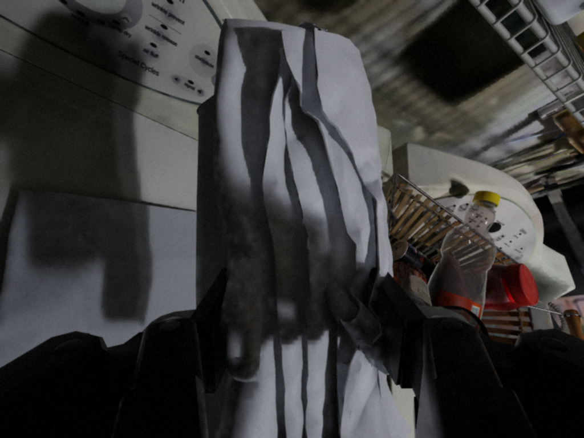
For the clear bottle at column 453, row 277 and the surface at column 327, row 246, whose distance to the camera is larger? Of the clear bottle at column 453, row 277 and the surface at column 327, row 246, the one sitting further away is the clear bottle at column 453, row 277.
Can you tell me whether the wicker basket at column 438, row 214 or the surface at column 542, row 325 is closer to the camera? For the wicker basket at column 438, row 214 versus the surface at column 542, row 325, closer to the camera is the wicker basket at column 438, row 214.
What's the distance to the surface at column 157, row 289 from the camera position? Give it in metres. Relative to the camera, the surface at column 157, row 289 sits at a depth of 0.292 metres.
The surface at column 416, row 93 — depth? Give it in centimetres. Measured from the camera, the surface at column 416, row 93 is 74.1 centimetres away.
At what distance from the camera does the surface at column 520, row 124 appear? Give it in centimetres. The surface at column 520, row 124 sits 81.2 centimetres from the camera.
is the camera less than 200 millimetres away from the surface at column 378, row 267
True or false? true
